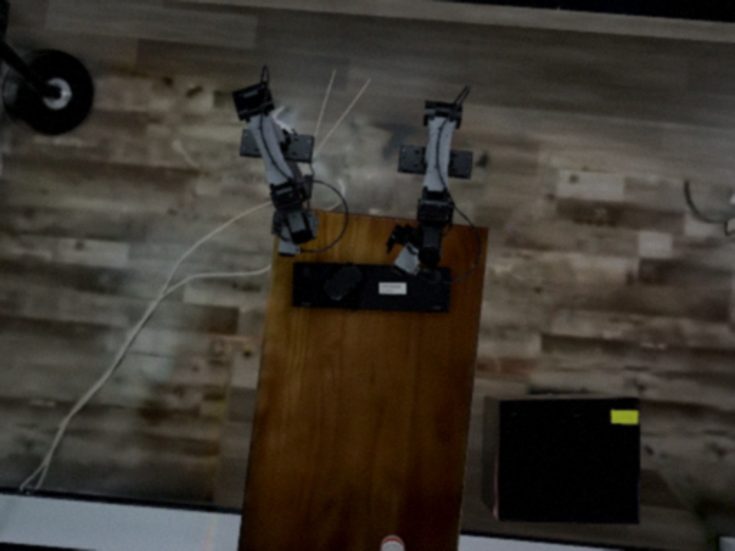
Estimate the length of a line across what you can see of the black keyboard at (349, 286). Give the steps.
Actual span ≈ 44.3 cm
Edges: (293, 282), (450, 294)
Apparent span = √((450 - 293)² + (294 - 282)²) = 157 px
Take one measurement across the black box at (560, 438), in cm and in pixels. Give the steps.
Actual span ≈ 38.5 cm
Edges: (560, 394), (560, 521)
Apparent span = 521 - 394 = 127 px
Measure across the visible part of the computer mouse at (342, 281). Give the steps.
Actual span ≈ 11.2 cm
Edges: (328, 293), (358, 268)
Apparent span = √((358 - 328)² + (293 - 268)²) = 39 px
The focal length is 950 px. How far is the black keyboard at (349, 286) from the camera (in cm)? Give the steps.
Distance from the camera = focal length · actual span / apparent span = 950 · 44.3 / 157 = 268.1 cm
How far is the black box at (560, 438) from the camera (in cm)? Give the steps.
Distance from the camera = focal length · actual span / apparent span = 950 · 38.5 / 127 = 288.0 cm
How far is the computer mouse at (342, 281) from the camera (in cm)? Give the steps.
Distance from the camera = focal length · actual span / apparent span = 950 · 11.2 / 39 = 272.8 cm
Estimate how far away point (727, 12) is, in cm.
340.7
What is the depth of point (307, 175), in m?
3.503
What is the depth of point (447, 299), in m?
2.679
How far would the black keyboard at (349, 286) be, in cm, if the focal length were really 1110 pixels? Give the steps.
Distance from the camera = focal length · actual span / apparent span = 1110 · 44.3 / 157 = 313.2 cm
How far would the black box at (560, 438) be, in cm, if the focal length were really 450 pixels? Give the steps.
Distance from the camera = focal length · actual span / apparent span = 450 · 38.5 / 127 = 136.4 cm
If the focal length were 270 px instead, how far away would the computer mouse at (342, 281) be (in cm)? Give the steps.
Distance from the camera = focal length · actual span / apparent span = 270 · 11.2 / 39 = 77.5 cm
